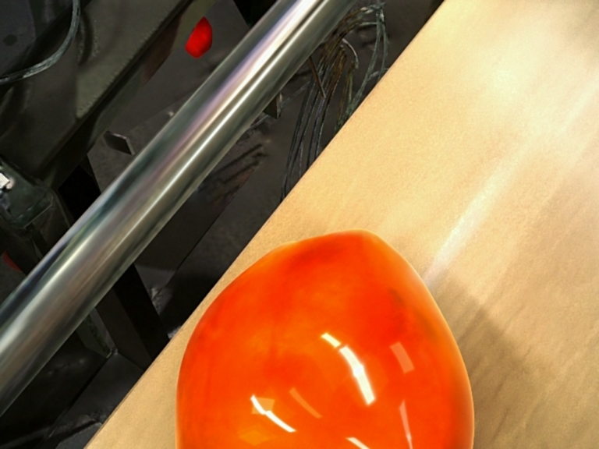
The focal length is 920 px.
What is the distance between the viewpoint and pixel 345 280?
0.22 meters

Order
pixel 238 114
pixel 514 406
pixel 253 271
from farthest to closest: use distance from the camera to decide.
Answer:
pixel 238 114, pixel 514 406, pixel 253 271

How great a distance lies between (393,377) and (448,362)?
0.77 inches

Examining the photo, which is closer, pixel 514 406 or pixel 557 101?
pixel 514 406

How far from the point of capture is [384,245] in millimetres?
249

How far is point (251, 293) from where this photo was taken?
0.742 ft

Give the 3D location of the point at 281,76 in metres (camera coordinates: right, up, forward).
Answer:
(-0.007, 0.059, 0.366)

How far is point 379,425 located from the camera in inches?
7.87

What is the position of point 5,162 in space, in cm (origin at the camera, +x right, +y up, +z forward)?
(-13.8, 2.9, 43.3)

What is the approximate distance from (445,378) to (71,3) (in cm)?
37.9

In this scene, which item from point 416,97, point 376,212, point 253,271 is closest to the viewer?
point 253,271

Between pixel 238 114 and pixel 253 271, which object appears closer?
pixel 253 271

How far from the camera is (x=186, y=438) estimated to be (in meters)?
0.21

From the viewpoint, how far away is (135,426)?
0.27 metres

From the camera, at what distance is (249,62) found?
35.8 cm

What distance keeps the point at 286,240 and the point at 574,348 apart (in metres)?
0.10

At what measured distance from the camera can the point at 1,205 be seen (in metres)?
0.43

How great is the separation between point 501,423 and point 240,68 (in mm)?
167

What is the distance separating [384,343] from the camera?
8.25 inches

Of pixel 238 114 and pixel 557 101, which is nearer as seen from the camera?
pixel 557 101

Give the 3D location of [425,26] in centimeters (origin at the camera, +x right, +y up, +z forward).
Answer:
(4.6, 7.3, 34.1)

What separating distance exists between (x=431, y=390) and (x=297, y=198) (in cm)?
11.3

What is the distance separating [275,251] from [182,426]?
56mm
